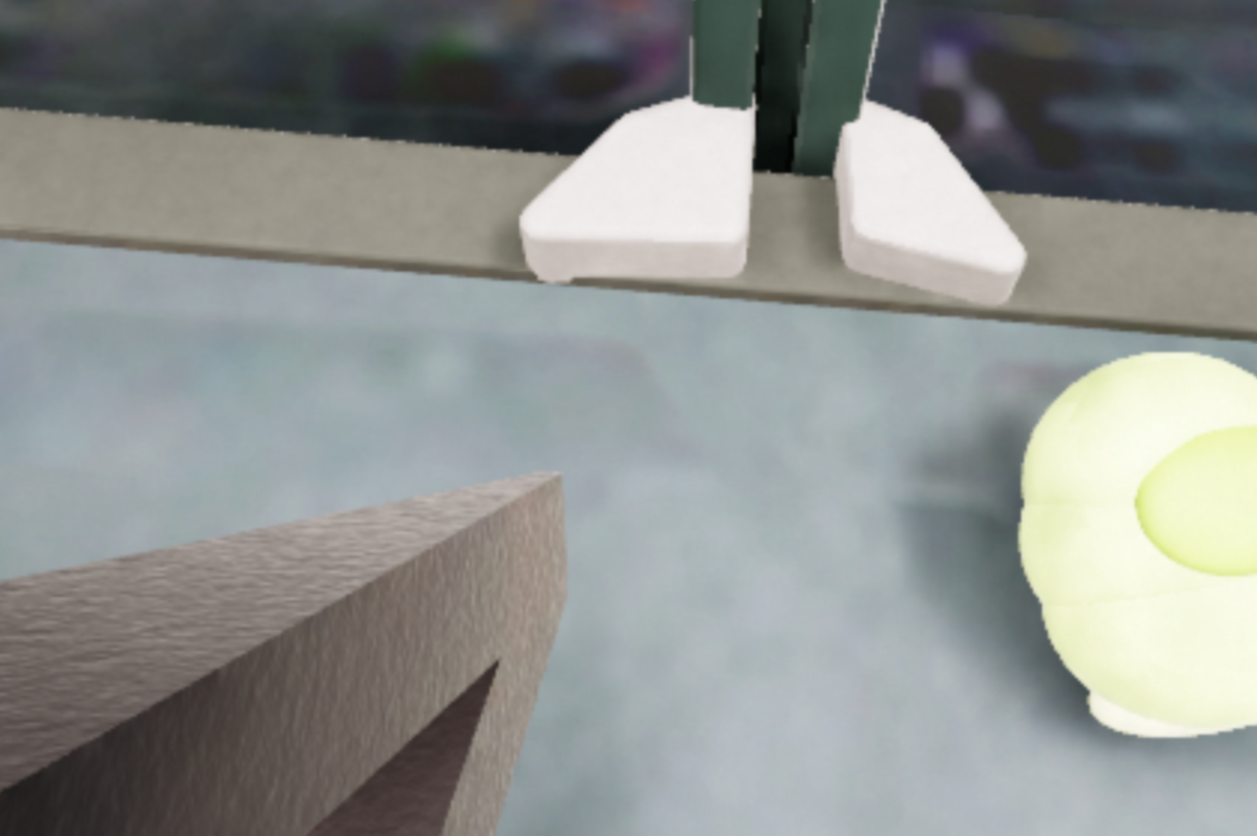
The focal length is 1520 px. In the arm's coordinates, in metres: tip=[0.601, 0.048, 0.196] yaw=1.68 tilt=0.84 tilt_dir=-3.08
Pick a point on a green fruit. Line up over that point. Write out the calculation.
Green fruit: at (1225, 619)
Going straight down, the gripper lands at: (821, 742)
Error right in the image ≈ 0.045 m
Error up in the image ≈ 0.009 m
Image right, in the arm's axes = (cos(yaw), sin(yaw)) = (cos(1.68), sin(1.68)) = (-0.109, 0.994)
Image up, in the arm's axes = (-sin(yaw), cos(yaw)) = (-0.994, -0.109)
Move = error right * image right + error up * image up = 0.045 * (-0.109, 0.994) + 0.009 * (-0.994, -0.109) = (-0.014, 0.044) m
Goal = tip + move = (0.601, 0.048) + (-0.014, 0.044) = (0.587, 0.092) m
Length of the move = sqrt((-0.014)^2 + 0.044^2) = 0.046 m
Already lined up (within 0.02 m)? 0.046 >= 0.02, so no
